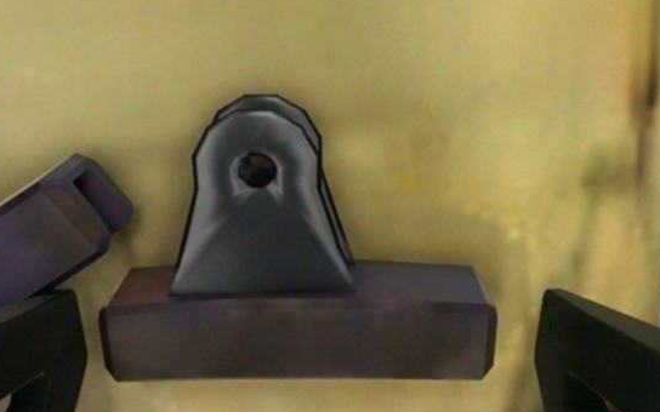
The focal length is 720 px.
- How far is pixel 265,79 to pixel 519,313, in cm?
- 6.1 centimetres
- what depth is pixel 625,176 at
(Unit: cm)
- 11.8 centimetres
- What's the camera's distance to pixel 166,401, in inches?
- 5.4 inches
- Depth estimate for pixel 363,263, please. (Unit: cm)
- 12.1 centimetres
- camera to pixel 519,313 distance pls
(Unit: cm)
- 12.9 centimetres
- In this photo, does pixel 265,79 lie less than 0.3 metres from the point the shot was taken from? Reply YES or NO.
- YES
